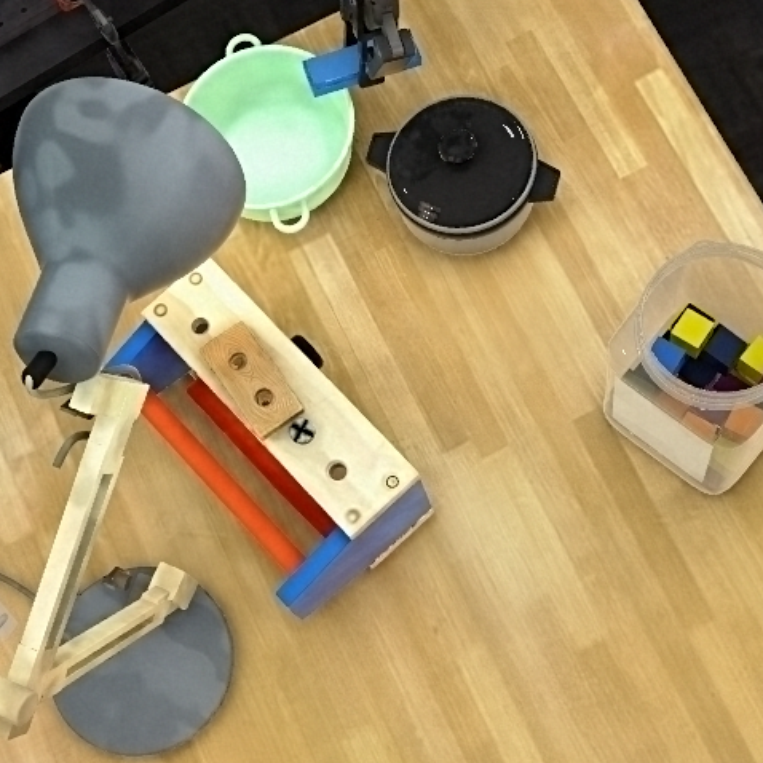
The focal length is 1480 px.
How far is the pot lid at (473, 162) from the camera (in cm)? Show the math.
True size ≈ 11.8 cm
Endpoints: (389, 162), (532, 162)
Size in the image = 532 - 389 = 143 px
Depth = focal length × true size / size in the image = 1480 × 11.8 / 143 = 122.1 cm
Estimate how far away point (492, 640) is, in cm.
116.7
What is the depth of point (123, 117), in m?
0.87
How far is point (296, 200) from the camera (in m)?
1.23
